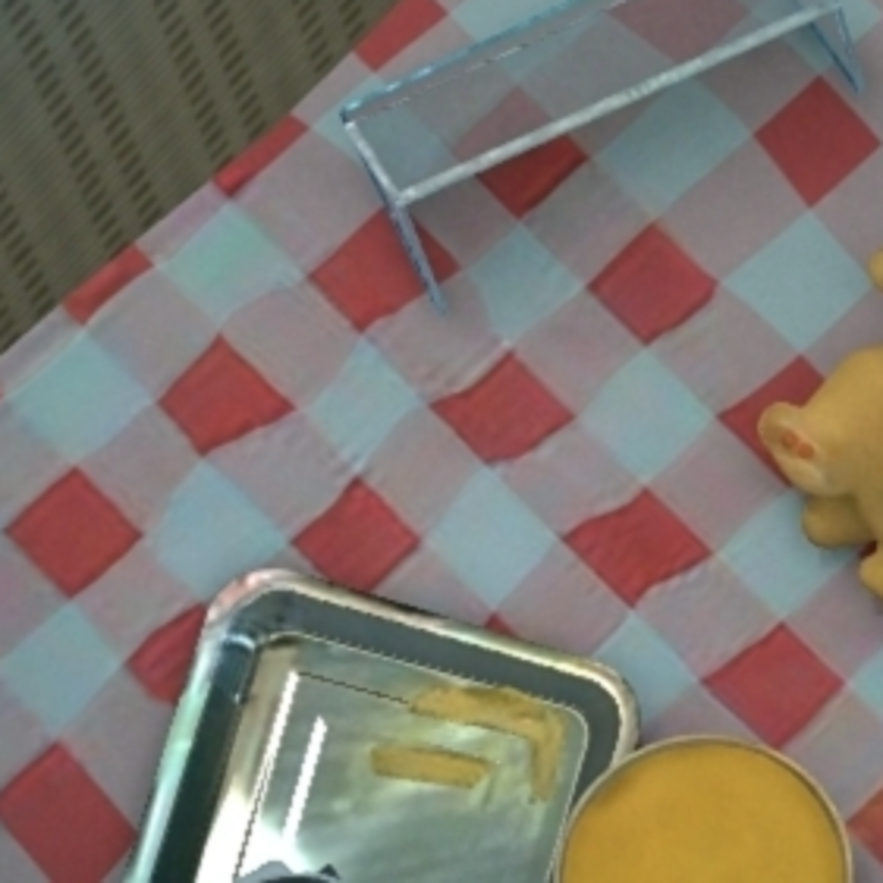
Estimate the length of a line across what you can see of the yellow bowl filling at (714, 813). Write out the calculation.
Physical size ≈ 9.6 cm
Opposite edges: (582, 813), (826, 813)
Size in pixels = 826 − 582 = 244 px
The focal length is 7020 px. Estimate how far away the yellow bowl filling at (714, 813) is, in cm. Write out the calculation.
Depth = focal length × physical size ÷ size in pixels = 7020 × 9.6 ÷ 244 = 276.2 cm
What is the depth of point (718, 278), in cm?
289.3
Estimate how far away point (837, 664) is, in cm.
282.7
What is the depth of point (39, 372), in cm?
290.3
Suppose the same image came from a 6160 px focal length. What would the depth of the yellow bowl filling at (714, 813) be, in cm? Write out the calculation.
Depth = focal length × physical size ÷ size in pixels = 6160 × 9.6 ÷ 244 = 242.4 cm
